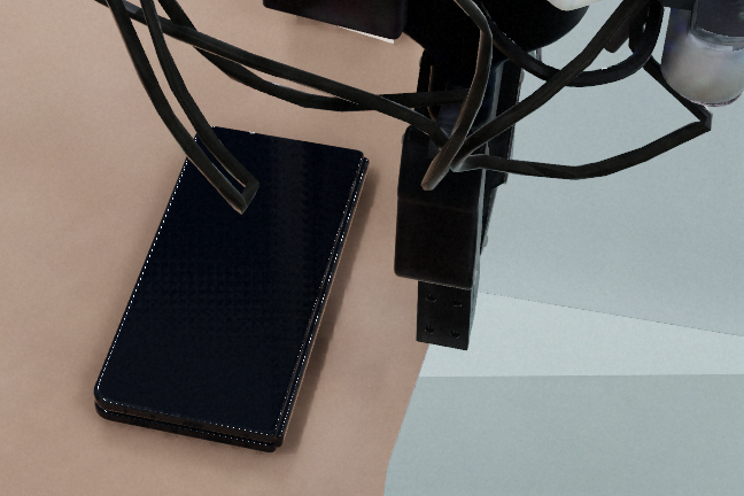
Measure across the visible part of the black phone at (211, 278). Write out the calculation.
Actual span ≈ 7.5 cm
Endpoints: (146, 258), (323, 313)
Span in pixels = √((323 − 146)² + (313 − 258)²) = 185 px
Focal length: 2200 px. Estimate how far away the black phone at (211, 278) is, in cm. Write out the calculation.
Distance = focal length × actual span ÷ span in pixels = 2200 × 7.5 ÷ 185 = 89.2 cm
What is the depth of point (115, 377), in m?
0.834
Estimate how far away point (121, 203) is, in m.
0.921
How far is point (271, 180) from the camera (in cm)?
91.0
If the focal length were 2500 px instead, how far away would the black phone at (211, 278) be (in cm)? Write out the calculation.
Distance = focal length × actual span ÷ span in pixels = 2500 × 7.5 ÷ 185 = 101.4 cm
